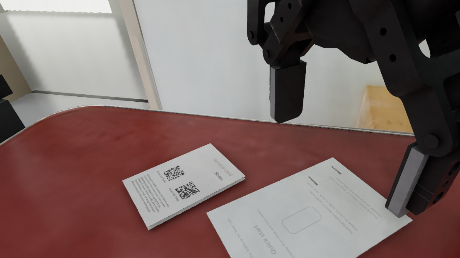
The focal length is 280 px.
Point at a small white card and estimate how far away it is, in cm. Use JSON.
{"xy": [171, 183], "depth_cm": 19.3}
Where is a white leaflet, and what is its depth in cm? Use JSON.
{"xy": [277, 240], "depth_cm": 15.9}
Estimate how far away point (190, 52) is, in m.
1.420
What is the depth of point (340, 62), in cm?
130.6
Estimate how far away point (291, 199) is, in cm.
18.3
